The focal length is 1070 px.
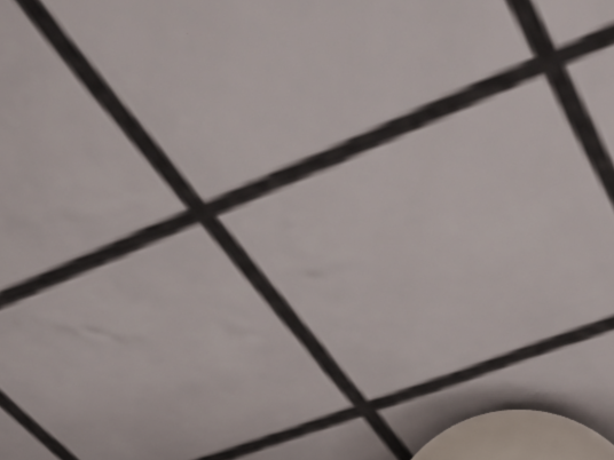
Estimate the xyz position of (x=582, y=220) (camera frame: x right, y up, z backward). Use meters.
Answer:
(0.034, 0.001, -0.130)

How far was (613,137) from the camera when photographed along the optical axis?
0.401 feet

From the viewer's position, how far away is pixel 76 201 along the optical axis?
140 millimetres

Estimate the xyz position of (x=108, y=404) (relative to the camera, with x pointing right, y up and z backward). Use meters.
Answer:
(-0.029, -0.026, -0.163)

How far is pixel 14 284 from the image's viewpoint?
151 mm

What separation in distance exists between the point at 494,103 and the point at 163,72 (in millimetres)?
38

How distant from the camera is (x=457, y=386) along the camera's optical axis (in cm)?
15.1

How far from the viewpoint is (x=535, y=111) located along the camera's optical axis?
0.122 m

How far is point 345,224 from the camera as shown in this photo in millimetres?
136

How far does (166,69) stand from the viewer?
126mm

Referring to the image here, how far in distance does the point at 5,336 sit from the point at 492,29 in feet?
0.272

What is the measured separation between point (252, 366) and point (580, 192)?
2.13 inches

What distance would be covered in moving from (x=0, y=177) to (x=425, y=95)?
55 millimetres

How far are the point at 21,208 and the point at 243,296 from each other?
0.030 m

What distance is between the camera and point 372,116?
12.6cm

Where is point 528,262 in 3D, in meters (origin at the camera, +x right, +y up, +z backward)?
(0.028, -0.004, -0.135)

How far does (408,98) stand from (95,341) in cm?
6.0

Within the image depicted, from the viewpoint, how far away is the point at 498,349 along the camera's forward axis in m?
0.145
